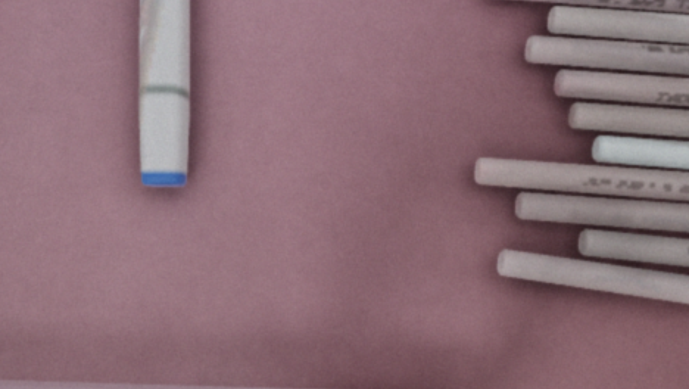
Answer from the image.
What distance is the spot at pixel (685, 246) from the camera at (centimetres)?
22.6 cm
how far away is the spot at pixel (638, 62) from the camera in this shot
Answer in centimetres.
23.0 cm
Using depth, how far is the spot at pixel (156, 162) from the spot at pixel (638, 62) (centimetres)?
15.5 cm
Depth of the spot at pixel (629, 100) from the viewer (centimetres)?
23.3 cm
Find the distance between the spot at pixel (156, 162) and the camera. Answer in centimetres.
22.4 cm
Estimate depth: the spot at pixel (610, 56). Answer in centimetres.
23.0 cm
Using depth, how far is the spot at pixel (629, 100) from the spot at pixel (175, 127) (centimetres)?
14.5 cm
